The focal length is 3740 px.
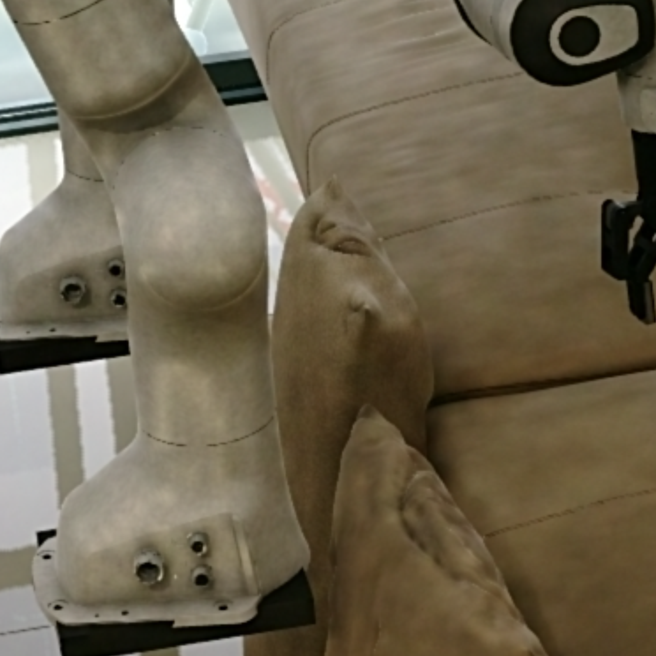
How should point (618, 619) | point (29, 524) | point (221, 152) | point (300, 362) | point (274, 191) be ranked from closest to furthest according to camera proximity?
1. point (221, 152)
2. point (618, 619)
3. point (300, 362)
4. point (29, 524)
5. point (274, 191)

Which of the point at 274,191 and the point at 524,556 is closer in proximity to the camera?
the point at 524,556

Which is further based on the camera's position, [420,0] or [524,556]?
[420,0]

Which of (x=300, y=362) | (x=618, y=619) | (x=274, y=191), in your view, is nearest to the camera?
(x=618, y=619)

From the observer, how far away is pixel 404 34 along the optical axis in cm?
402.6

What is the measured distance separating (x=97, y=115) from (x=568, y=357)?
76.7 centimetres

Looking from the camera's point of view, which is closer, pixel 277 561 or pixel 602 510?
pixel 277 561

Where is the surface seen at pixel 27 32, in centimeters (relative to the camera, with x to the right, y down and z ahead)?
(-22.1, -21.7, 275.5)

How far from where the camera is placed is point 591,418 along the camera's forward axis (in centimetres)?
331.1

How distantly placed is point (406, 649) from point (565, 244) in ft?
2.548

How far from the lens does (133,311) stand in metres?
2.862

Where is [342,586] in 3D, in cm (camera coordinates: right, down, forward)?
(1.2, 20.7, 298.9)

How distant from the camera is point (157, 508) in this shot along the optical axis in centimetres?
292.9

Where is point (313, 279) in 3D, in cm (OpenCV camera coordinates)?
(-1.3, -4.3, 328.8)

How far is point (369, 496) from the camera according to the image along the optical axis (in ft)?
9.797

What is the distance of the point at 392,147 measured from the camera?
12.508 ft

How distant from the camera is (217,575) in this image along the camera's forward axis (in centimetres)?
294.9

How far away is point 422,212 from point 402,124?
0.632ft

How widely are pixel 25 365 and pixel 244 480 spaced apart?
502 millimetres

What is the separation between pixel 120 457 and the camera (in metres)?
2.979

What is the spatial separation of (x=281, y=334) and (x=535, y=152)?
520mm

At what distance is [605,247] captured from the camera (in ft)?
9.596

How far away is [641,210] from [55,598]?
55.8 cm
